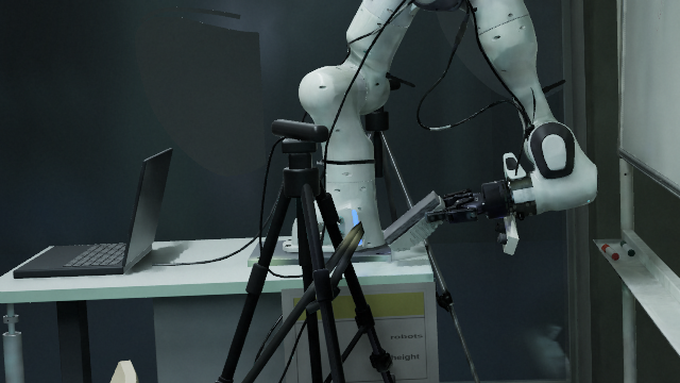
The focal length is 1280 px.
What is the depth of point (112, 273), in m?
2.64
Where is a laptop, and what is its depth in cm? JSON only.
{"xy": [50, 260], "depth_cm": 276.2}
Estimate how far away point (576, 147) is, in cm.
253.3
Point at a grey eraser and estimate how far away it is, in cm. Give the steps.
Position in the image: (406, 230)
Edge pixels: (389, 246), (444, 202)
Span in the image = √((444 − 389)² + (246 − 202)²) = 70 px
Actual span ≈ 14.1 cm
Distance = focal length × actual span / span in the image = 1280 × 14.1 / 70 = 257.8 cm
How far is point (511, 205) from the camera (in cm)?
255.2
